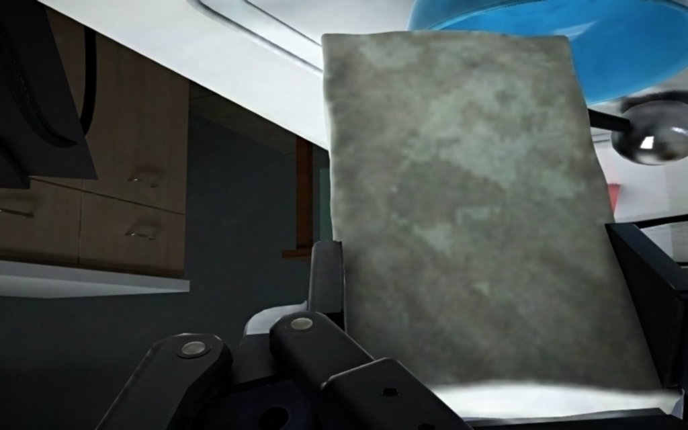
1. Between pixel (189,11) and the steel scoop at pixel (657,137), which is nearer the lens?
Pixel (189,11).
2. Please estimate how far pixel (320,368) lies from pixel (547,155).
Approximately 9.4 cm.
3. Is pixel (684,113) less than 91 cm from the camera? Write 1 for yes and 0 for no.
1
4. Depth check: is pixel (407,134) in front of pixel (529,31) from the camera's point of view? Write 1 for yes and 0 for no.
1
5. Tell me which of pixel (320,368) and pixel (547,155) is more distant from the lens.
Pixel (547,155).
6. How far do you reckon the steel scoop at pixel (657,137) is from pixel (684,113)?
Approximately 2.1 cm.
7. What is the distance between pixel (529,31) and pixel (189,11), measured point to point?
Approximately 15.5 cm.
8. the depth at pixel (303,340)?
Approximately 11.6 cm.
